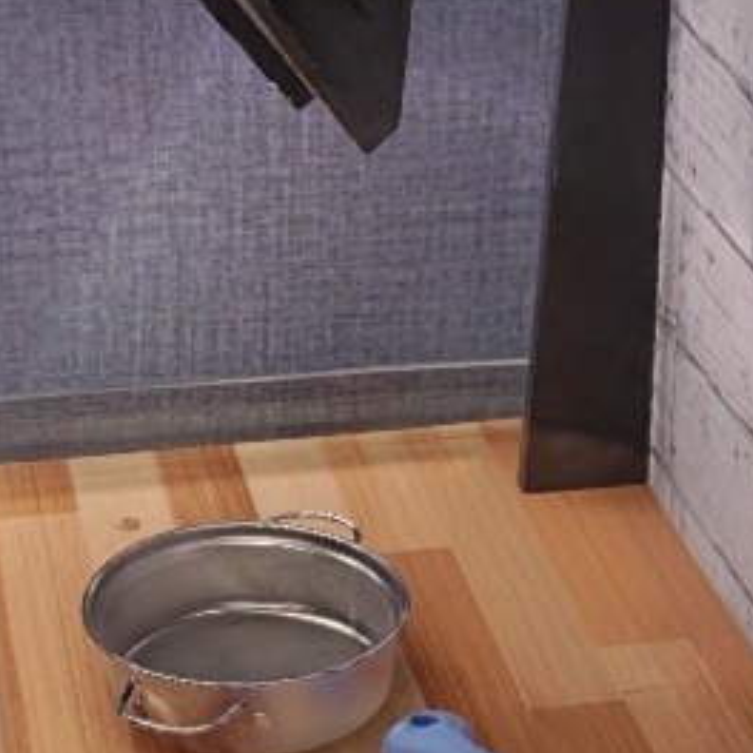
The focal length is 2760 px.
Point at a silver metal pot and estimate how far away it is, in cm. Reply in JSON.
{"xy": [318, 648], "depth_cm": 83.7}
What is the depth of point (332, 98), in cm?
71.9
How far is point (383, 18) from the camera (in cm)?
71.9
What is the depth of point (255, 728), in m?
0.775
